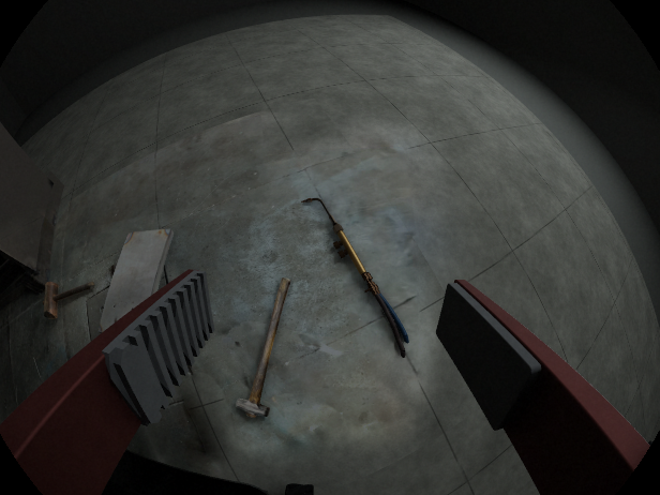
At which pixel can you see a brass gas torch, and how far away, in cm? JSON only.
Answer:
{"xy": [347, 246], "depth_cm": 76.1}

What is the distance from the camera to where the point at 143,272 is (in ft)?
2.203

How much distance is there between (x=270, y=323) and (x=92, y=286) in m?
0.719

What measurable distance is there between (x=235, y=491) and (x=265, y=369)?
33.2 cm

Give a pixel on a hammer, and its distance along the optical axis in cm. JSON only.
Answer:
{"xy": [242, 404], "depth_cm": 55.4}

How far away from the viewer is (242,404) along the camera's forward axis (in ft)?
1.816

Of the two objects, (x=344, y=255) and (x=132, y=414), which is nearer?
(x=132, y=414)

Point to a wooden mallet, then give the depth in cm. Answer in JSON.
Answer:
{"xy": [53, 297], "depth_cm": 59.7}

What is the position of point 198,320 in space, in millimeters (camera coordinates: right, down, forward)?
(-36, 20, 62)

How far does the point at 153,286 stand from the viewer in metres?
0.649

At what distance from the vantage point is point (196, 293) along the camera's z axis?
0.063 metres

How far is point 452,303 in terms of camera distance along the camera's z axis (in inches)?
2.61

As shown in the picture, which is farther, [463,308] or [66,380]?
[463,308]

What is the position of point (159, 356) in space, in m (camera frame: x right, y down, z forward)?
(-0.035, 0.022, 0.042)

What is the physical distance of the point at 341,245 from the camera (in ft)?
2.547

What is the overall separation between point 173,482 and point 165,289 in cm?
69.9

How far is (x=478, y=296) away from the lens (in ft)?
0.197

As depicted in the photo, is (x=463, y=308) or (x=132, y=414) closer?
(x=132, y=414)

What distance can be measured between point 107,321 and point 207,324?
845 millimetres

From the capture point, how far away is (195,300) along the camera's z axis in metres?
0.061
